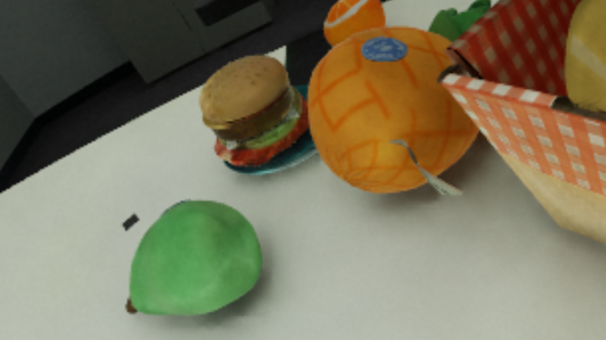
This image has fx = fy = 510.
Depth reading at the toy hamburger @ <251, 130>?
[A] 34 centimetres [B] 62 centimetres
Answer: [A] 34 centimetres
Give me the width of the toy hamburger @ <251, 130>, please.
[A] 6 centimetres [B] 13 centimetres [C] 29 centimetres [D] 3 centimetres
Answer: [A] 6 centimetres
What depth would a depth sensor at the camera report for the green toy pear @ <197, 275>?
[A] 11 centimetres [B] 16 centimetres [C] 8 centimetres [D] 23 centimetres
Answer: [D] 23 centimetres
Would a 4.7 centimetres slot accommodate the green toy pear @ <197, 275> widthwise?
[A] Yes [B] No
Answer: [B] No
